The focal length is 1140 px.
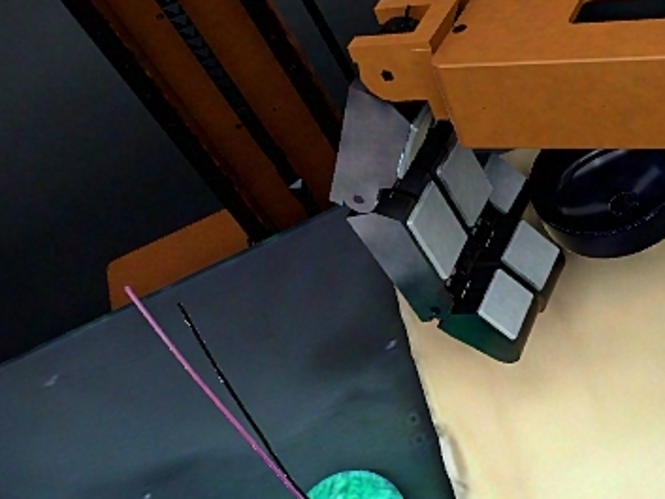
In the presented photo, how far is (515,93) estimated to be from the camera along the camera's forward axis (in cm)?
36.9

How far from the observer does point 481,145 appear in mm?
393

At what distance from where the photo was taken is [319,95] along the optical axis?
1015mm

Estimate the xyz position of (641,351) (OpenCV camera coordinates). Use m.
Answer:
(0.140, 0.046, 0.514)

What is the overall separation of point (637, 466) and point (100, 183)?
154.9cm

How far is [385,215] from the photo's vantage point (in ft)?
1.48

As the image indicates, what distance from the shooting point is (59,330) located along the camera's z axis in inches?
70.00

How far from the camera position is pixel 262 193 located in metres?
1.15

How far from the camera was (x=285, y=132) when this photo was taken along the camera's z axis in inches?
42.99

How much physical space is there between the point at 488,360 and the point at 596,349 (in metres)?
0.05

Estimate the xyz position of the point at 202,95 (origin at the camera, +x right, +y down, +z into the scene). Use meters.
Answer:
(-0.119, -0.141, 1.033)

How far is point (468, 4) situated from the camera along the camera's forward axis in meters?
0.40

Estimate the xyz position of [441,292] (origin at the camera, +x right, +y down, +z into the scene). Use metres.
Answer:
(0.046, 0.018, 0.475)

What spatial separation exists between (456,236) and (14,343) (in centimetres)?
144.4

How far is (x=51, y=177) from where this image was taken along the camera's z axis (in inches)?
78.26

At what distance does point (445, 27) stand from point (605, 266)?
0.20 m
